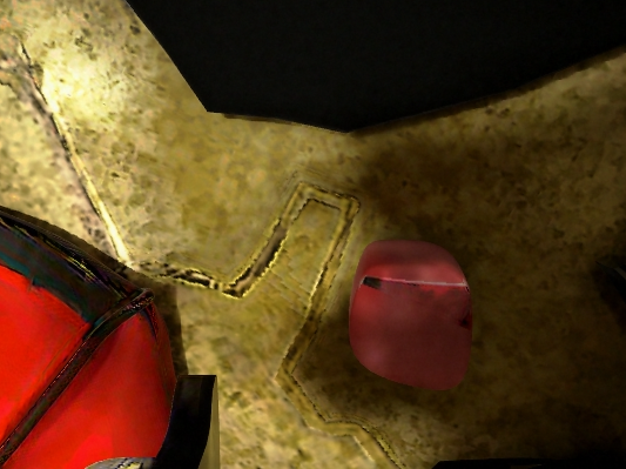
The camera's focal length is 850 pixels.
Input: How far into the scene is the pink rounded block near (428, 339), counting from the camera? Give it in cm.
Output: approximately 30.1 centimetres
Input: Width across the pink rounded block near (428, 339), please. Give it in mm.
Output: approximately 43 millimetres
